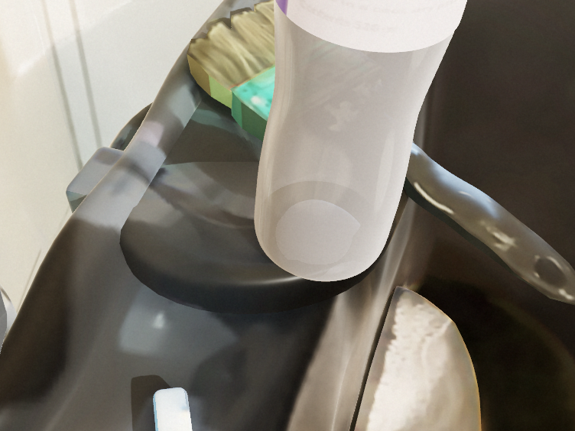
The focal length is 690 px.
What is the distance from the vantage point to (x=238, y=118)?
0.33m

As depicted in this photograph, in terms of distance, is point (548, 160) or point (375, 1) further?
point (548, 160)

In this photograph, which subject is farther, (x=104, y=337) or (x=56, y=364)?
(x=104, y=337)

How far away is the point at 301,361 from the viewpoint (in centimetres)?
27.5

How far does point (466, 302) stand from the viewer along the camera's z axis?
57.4 cm

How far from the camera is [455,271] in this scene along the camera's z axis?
0.58 m

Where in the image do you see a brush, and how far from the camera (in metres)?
(547, 273), 0.279 metres

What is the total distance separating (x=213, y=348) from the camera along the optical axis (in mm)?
270

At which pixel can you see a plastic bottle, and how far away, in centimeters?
(378,56), 18.9 centimeters

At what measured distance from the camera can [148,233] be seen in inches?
11.02

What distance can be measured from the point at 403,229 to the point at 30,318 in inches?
13.28

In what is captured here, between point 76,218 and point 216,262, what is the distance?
59mm

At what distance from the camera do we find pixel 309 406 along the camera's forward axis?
1.020 feet

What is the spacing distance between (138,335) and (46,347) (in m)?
0.04

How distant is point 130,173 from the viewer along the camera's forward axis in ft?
0.97

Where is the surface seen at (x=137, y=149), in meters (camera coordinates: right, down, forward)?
(-0.066, -0.029, 0.304)

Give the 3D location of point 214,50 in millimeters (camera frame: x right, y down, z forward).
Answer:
(-36, -81, 335)

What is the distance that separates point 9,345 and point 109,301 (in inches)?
1.72

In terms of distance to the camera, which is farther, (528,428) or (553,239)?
(553,239)
